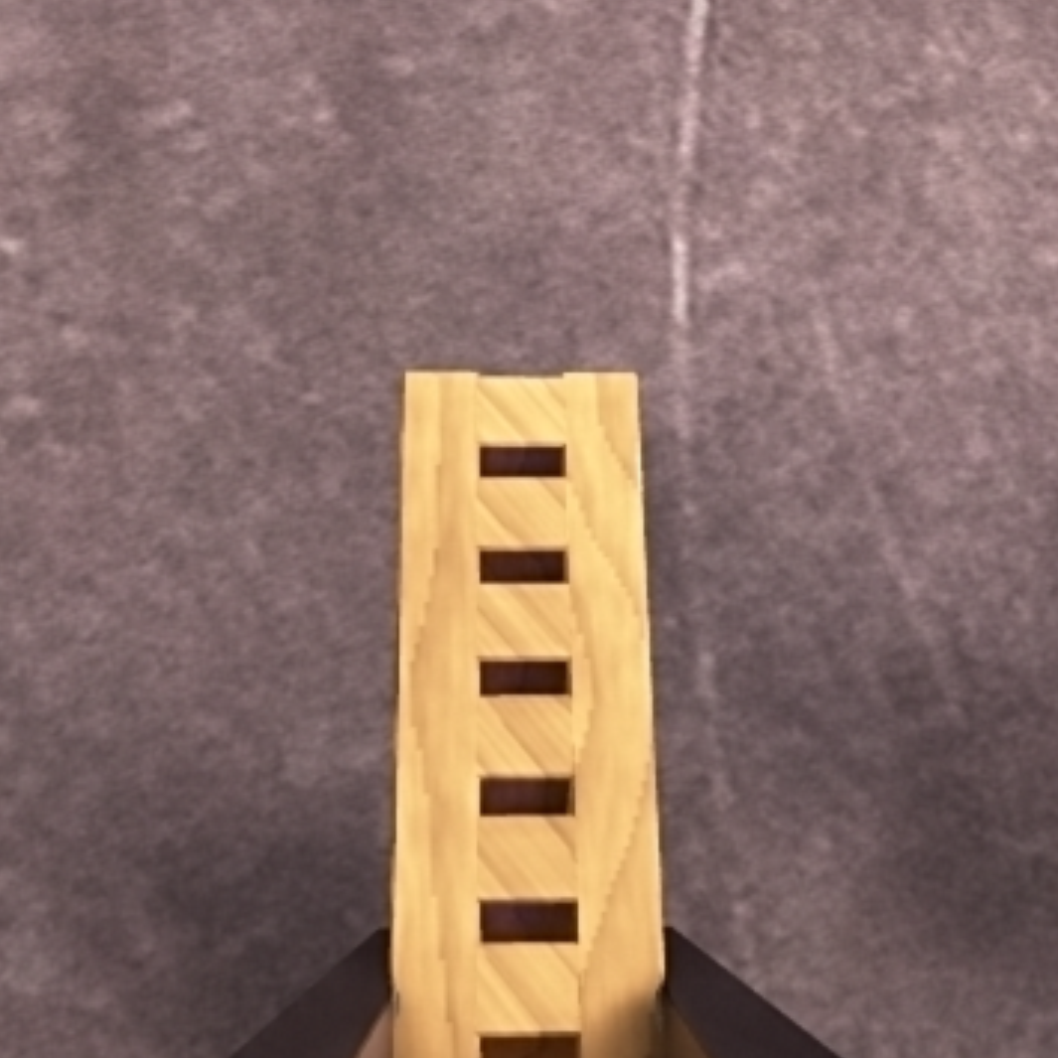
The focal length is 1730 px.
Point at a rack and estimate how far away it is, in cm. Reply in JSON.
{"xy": [534, 496], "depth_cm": 14.1}
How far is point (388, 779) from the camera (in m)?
0.261
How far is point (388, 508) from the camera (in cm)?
28.1
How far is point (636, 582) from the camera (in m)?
0.139
